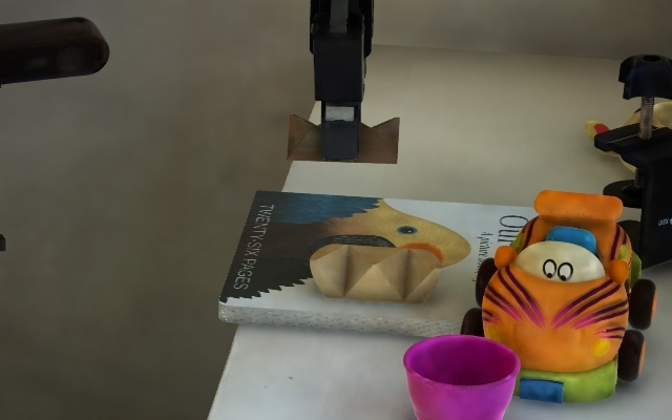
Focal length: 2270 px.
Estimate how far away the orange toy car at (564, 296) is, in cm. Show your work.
Physical size ≈ 10.0 cm
Opposite edges: (476, 276), (652, 317)
Size in the image = √((652 - 476)² + (317 - 276)²) = 181 px
Distance = focal length × physical size / size in the image = 2270 × 10.0 / 181 = 125.4 cm
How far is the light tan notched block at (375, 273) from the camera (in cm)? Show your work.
Physical size ≈ 7.3 cm
Opposite edges: (310, 269), (438, 277)
Size in the image = √((438 - 310)² + (277 - 269)²) = 128 px
Distance = focal length × physical size / size in the image = 2270 × 7.3 / 128 = 129.5 cm
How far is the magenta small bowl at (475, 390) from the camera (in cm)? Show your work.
Physical size ≈ 5.6 cm
Opposite edges: (406, 377), (515, 377)
Size in the image = 515 - 406 = 109 px
Distance = focal length × physical size / size in the image = 2270 × 5.6 / 109 = 116.6 cm
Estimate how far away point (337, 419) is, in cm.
118.5
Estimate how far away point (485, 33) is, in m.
1.719
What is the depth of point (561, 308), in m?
1.196
